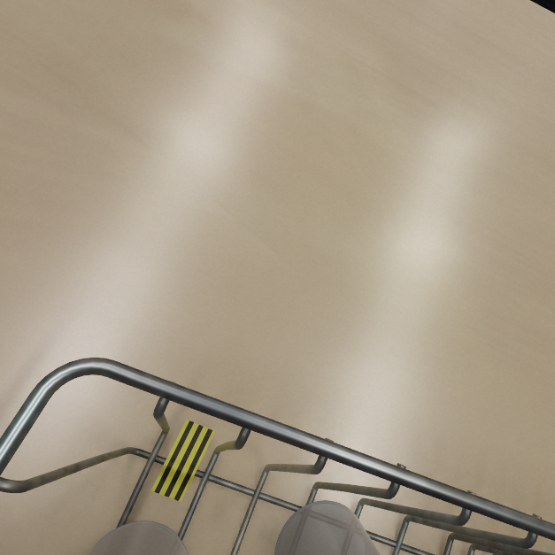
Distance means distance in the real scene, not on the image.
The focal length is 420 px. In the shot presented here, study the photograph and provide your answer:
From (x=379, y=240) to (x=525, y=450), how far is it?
0.149m

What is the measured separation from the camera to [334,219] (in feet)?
0.830

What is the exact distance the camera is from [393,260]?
0.824ft

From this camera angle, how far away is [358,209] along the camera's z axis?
0.842ft

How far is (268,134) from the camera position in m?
0.261

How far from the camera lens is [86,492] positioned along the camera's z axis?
0.204 meters

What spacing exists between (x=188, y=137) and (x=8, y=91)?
95mm

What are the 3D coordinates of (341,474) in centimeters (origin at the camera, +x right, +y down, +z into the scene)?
(3.4, 10.1, 21.8)

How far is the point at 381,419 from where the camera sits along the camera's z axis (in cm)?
22.7

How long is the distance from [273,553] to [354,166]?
0.216 m

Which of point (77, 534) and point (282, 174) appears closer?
point (77, 534)

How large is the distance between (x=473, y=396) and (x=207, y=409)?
0.578 feet

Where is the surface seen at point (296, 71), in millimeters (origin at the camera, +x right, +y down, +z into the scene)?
(14, -137, 276)

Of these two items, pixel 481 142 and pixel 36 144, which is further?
pixel 481 142

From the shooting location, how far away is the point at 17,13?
0.259m

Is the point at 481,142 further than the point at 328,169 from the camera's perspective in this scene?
Yes

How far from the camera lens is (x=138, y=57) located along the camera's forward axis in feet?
0.861
